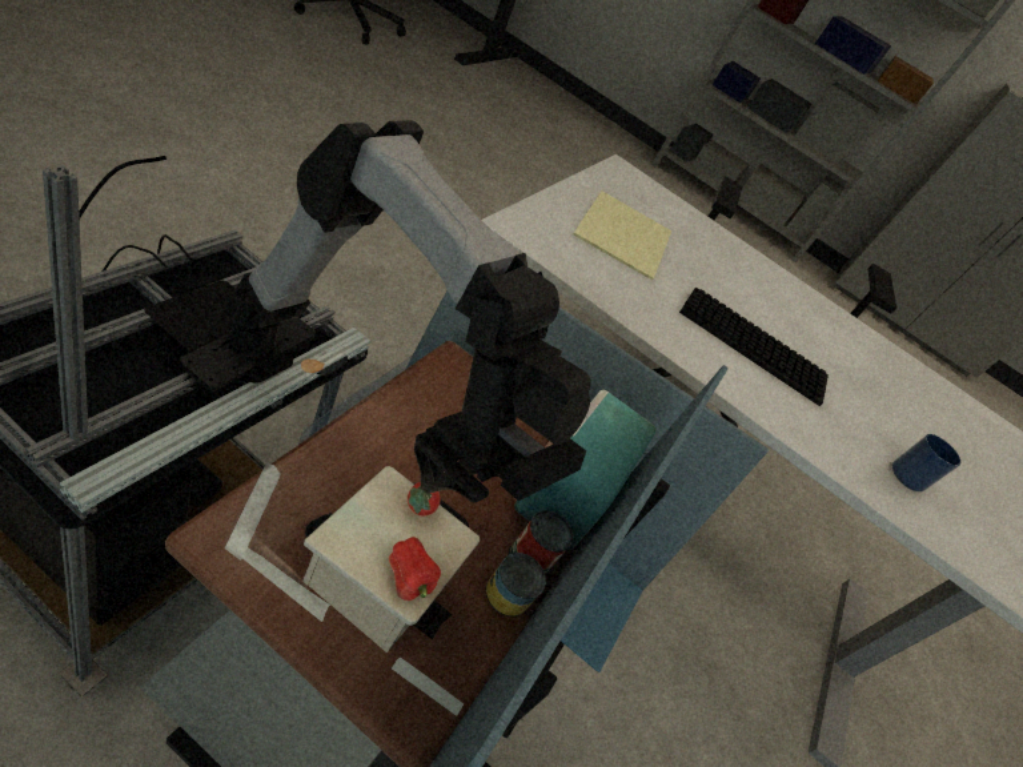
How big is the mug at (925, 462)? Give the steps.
True span ~ 12.3 cm
Edge pixels: (900, 482), (950, 444)
Apparent span = sqrt((950 - 900)**2 + (482 - 444)**2) = 63 px
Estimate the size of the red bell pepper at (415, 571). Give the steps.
True span ~ 6.6 cm
Edge pixels: (408, 538), (421, 597)
Apparent span = sqrt((421 - 408)**2 + (597 - 538)**2) = 60 px
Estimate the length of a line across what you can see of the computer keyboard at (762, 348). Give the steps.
True span ~ 35.7 cm
Edge pixels: (687, 298), (825, 390)
Apparent span = sqrt((825 - 687)**2 + (390 - 298)**2) = 166 px
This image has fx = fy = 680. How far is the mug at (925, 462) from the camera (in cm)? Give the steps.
Distance from the camera = focal length * true span / apparent span = 680 * 12.3 / 63 = 132.8 cm
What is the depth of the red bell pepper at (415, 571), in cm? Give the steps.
Distance from the camera = focal length * true span / apparent span = 680 * 6.6 / 60 = 74.8 cm
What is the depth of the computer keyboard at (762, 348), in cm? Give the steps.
Distance from the camera = focal length * true span / apparent span = 680 * 35.7 / 166 = 146.2 cm
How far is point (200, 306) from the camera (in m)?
1.036
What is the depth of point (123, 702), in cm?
122.3
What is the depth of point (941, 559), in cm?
124.9
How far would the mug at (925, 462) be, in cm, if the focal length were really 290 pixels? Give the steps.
Distance from the camera = focal length * true span / apparent span = 290 * 12.3 / 63 = 56.6 cm
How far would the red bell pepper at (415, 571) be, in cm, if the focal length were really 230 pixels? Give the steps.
Distance from the camera = focal length * true span / apparent span = 230 * 6.6 / 60 = 25.3 cm
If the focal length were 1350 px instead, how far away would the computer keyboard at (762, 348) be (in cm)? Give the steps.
Distance from the camera = focal length * true span / apparent span = 1350 * 35.7 / 166 = 290.3 cm
